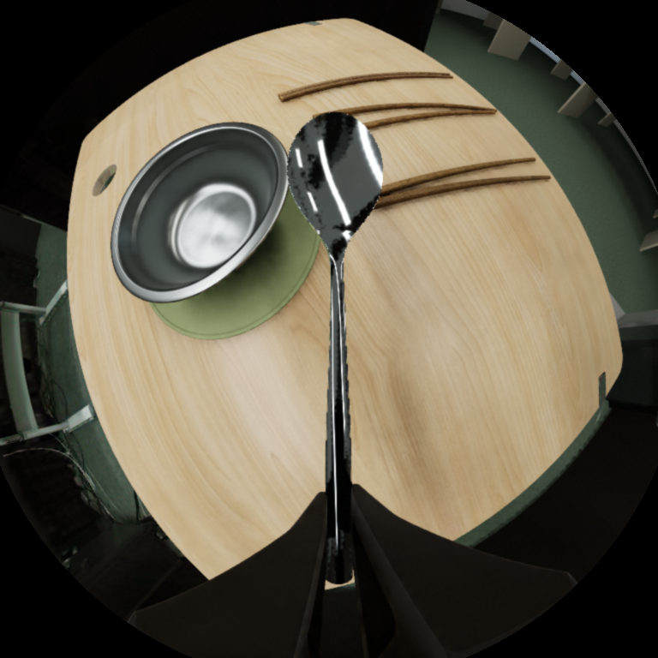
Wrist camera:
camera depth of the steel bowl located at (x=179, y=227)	17 cm.
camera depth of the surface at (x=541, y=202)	17 cm.
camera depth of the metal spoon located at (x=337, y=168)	8 cm.
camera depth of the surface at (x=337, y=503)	7 cm.
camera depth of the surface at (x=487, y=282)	17 cm.
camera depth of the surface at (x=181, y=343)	17 cm.
